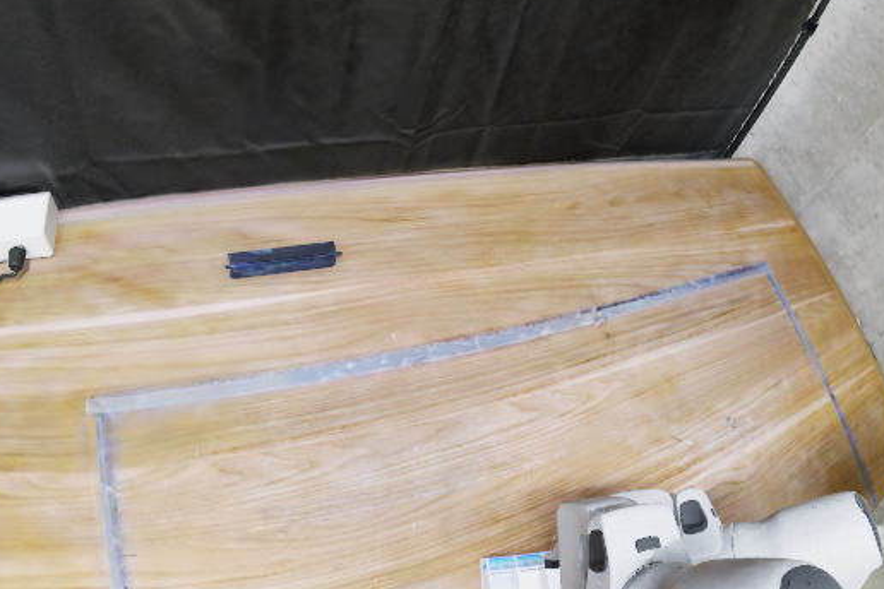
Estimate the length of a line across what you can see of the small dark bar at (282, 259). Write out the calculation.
True size ≈ 14.0 cm
Edges: (224, 266), (342, 253)
Size in pixels = √((342 - 224)² + (266 - 253)²) = 119 px
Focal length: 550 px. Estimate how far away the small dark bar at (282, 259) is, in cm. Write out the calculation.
Depth = focal length × true size / size in pixels = 550 × 14.0 / 119 = 64.7 cm
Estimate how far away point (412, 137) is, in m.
0.71
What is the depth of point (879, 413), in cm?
67.3
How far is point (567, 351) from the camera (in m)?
0.65
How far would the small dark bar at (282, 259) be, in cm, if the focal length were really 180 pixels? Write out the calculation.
Depth = focal length × true size / size in pixels = 180 × 14.0 / 119 = 21.2 cm
